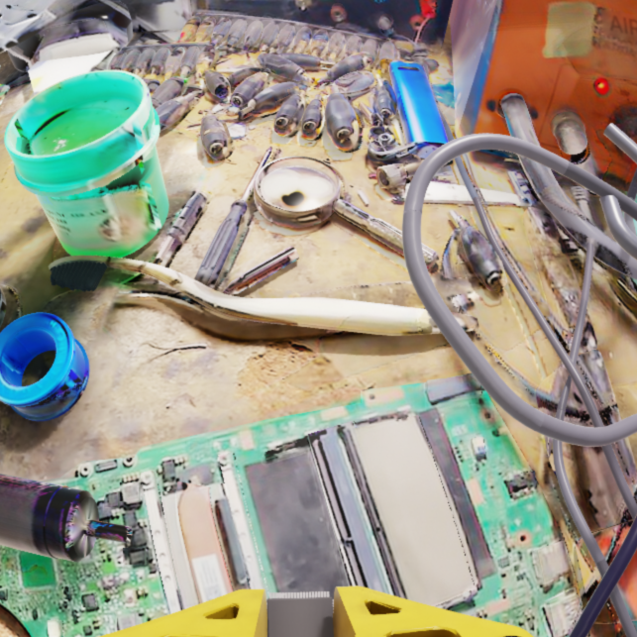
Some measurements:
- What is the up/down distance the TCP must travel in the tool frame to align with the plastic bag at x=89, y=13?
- 218 mm up.
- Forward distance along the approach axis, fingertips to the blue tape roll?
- 93 mm.
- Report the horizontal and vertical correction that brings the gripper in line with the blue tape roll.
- 96 mm left, then 3 mm up.
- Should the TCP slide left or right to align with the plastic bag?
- Left.
